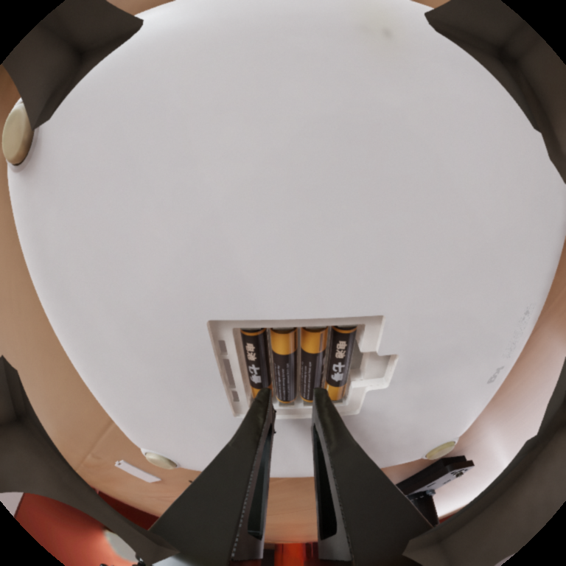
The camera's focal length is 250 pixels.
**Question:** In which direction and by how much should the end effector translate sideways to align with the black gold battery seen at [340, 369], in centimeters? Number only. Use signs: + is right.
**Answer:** 1.9

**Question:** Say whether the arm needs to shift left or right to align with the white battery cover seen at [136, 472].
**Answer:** left

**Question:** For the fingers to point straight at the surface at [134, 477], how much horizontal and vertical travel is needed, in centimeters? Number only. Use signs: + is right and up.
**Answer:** (-24.2, -30.7)

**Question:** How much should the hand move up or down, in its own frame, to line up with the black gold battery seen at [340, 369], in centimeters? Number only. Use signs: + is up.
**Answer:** 1.2

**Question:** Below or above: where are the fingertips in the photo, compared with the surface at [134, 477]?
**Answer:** above

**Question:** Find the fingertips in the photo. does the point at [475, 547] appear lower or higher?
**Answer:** lower

